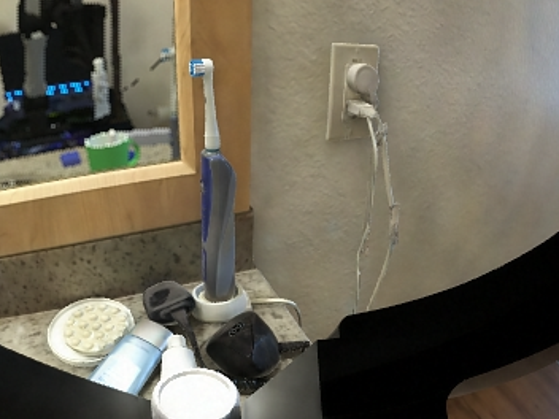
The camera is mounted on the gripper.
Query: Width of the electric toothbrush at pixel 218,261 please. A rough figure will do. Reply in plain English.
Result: Somewhere near 3 centimeters.
